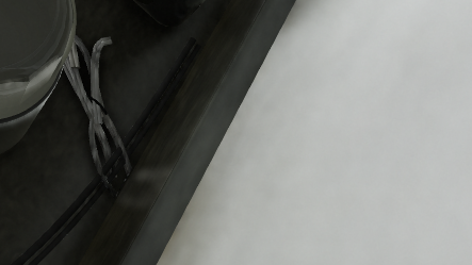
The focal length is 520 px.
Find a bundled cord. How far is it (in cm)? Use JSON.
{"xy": [98, 108], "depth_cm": 39.2}
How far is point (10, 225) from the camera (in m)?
0.372
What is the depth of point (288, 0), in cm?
36.3
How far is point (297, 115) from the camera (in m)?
0.253
